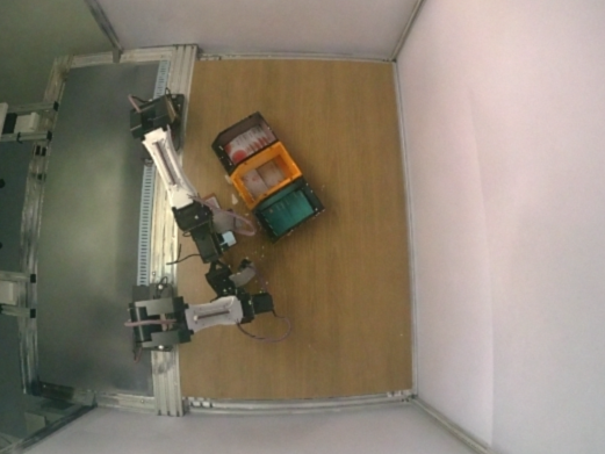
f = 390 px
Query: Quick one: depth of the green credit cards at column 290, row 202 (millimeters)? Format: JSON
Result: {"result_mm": 1160}
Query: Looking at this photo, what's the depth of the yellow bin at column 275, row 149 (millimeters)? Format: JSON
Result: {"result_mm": 1129}
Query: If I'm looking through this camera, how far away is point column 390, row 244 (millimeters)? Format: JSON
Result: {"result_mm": 1168}
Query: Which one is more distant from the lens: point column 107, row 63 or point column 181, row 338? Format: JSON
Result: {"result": "point column 107, row 63"}
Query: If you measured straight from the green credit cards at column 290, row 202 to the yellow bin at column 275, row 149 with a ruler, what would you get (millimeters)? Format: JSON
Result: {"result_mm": 166}
